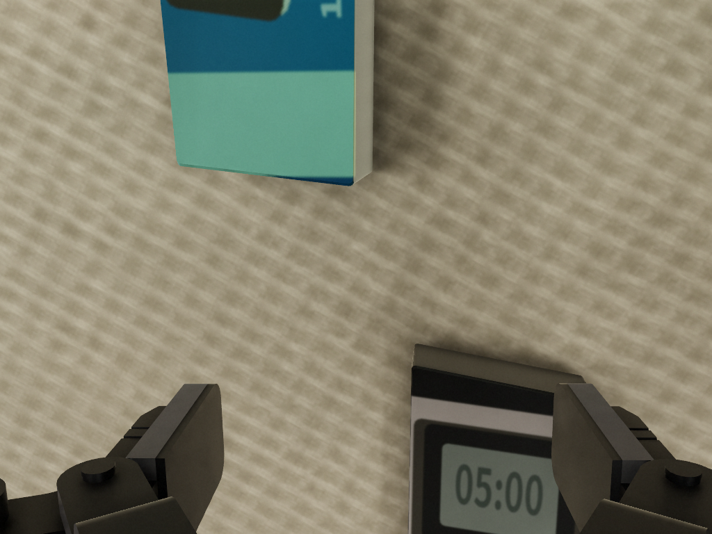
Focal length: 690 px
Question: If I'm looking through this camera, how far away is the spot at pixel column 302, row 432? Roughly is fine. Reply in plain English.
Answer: The camera is separated from the spot at pixel column 302, row 432 by 23 cm.

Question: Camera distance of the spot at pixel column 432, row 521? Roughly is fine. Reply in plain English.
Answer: The z-distance from the camera to the spot at pixel column 432, row 521 is 21 cm.

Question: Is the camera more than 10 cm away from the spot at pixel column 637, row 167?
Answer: yes

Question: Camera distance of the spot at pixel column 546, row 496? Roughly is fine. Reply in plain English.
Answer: Seen from the camera, the spot at pixel column 546, row 496 lies at a depth of 21 cm.

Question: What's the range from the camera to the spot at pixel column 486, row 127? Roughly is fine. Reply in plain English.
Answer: In this image, the depth of the spot at pixel column 486, row 127 is roughly 21 cm.

